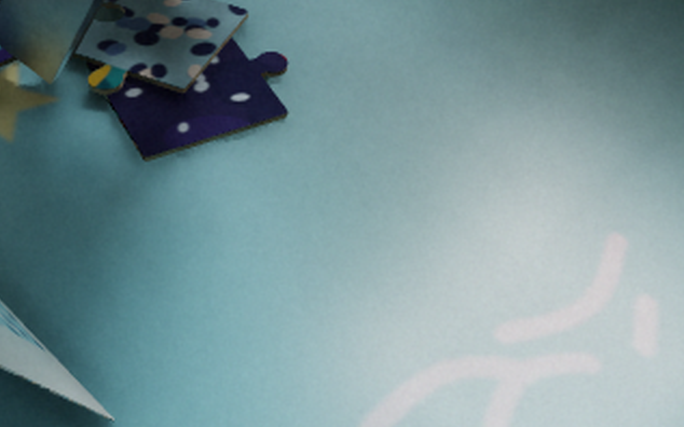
Q: Determine whether the point at (590, 389) is positioned farther from the camera than the point at (527, 193).
A: no
Q: Could you estimate how far the point at (682, 223) is from the camera, in centimetres?
A: about 25.9 cm
Q: Identify whichever of the point at (111, 162) and the point at (227, 387) lies farther from the camera.
A: the point at (111, 162)
Q: camera to the point at (35, 26) distance pls
(in centimetres)
A: about 23.5 cm
